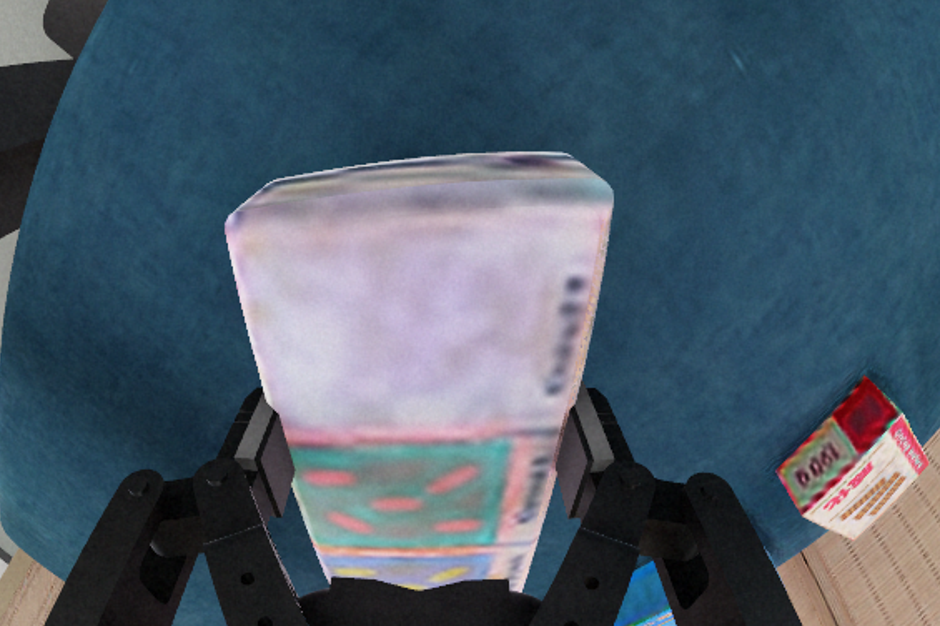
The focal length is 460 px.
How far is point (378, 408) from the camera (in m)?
0.106
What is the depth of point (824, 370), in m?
0.226
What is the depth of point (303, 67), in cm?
15.8
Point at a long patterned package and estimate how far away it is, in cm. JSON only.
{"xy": [458, 303], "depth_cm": 9.2}
